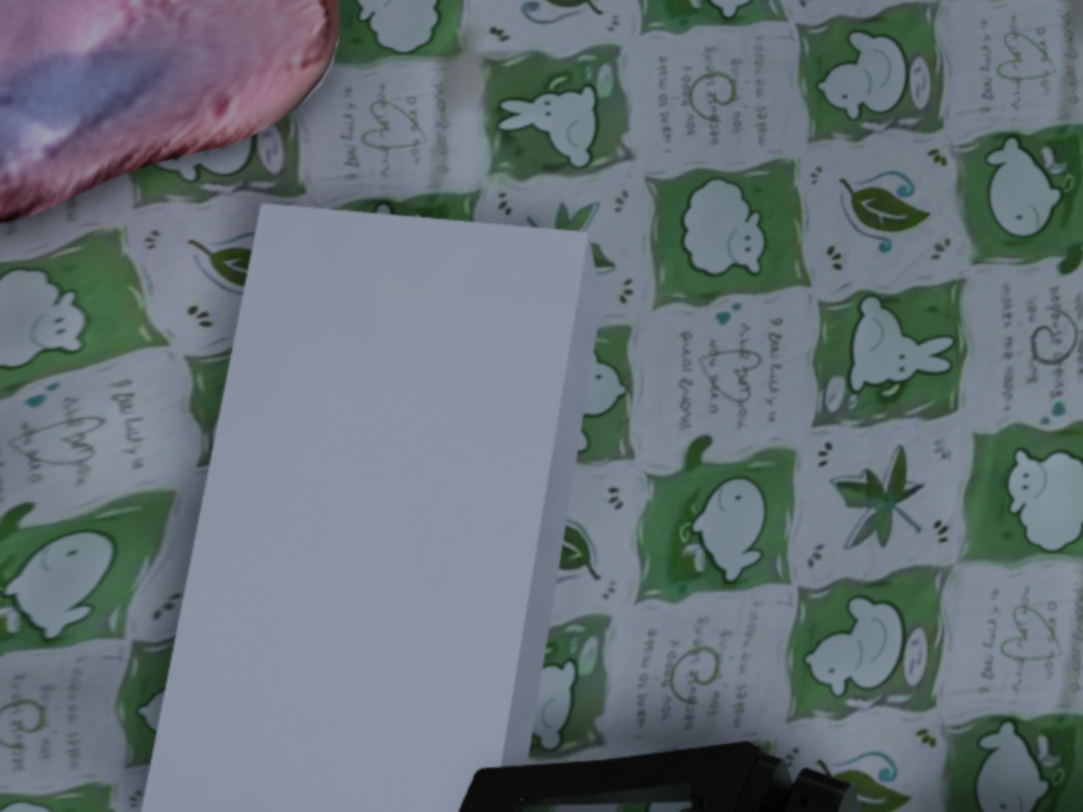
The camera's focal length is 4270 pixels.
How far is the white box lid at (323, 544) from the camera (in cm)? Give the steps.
Real size ≈ 10.0 cm
Edge pixels: (198, 524), (556, 582)
Apparent size = √((556 − 198)² + (582 − 524)²) = 363 px
Distance from the camera = focal length × real size ÷ apparent size = 4270 × 10.0 ÷ 363 = 117.6 cm
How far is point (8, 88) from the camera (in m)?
1.386
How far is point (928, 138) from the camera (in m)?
1.334
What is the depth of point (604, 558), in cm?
130.1
